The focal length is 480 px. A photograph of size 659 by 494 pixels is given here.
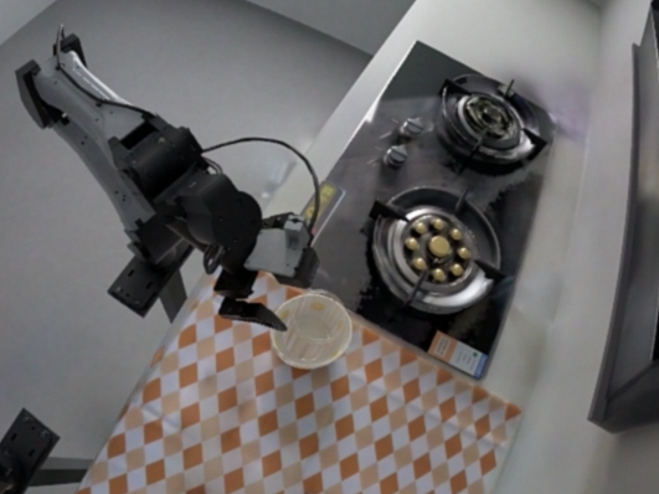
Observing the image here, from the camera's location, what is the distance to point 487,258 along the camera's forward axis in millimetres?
895

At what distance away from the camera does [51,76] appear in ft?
1.596

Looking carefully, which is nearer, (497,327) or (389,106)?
(497,327)

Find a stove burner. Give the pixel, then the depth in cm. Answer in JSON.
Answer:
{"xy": [401, 205], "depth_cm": 91.5}

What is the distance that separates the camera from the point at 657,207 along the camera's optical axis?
0.560 m

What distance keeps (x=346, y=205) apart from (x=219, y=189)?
1.649 ft

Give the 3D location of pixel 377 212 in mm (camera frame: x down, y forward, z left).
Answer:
(-63, 885, -89)

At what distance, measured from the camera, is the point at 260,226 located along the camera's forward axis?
470 millimetres

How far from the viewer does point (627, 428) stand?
1.616ft

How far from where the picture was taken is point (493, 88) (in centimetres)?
111.9

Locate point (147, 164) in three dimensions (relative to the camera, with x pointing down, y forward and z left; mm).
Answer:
(-82, 457, 183)

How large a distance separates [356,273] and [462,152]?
39.6 centimetres

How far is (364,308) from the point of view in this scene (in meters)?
0.836

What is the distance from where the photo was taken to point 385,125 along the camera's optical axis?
102.5 centimetres

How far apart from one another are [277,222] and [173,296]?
447mm

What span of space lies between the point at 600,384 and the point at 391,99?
2.503 feet

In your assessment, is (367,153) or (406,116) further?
(406,116)

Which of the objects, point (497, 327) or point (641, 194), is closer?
point (641, 194)
